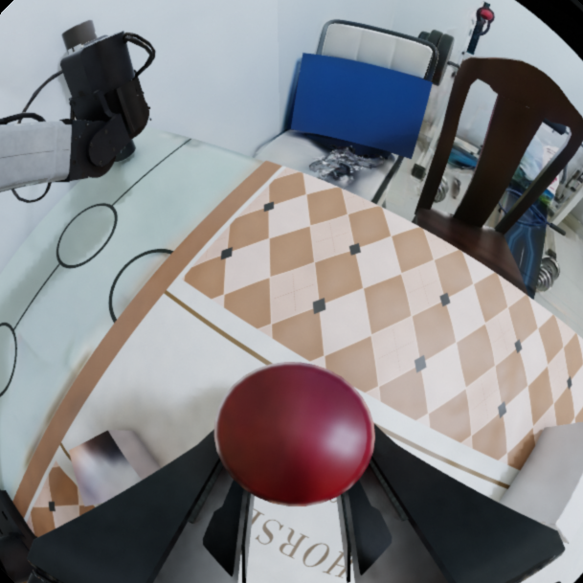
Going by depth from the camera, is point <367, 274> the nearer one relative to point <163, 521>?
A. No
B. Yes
A.

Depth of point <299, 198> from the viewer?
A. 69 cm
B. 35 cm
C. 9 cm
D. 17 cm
B.

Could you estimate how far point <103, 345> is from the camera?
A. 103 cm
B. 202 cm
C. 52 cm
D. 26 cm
D.

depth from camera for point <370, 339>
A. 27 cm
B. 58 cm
A.

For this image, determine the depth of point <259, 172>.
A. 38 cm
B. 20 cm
A.

